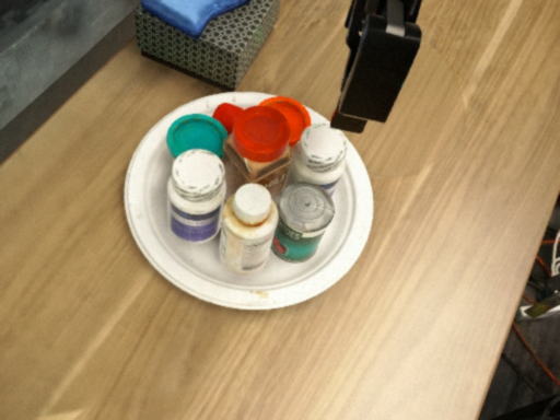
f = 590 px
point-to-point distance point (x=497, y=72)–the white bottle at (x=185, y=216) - 40.6 centimeters
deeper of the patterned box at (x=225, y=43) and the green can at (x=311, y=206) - the patterned box
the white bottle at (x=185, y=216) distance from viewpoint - 45.8 centimeters
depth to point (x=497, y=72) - 66.0 centimeters
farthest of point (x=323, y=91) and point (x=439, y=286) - point (x=323, y=91)
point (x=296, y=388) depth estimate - 45.9 centimeters
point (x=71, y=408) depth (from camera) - 42.8 centimeters
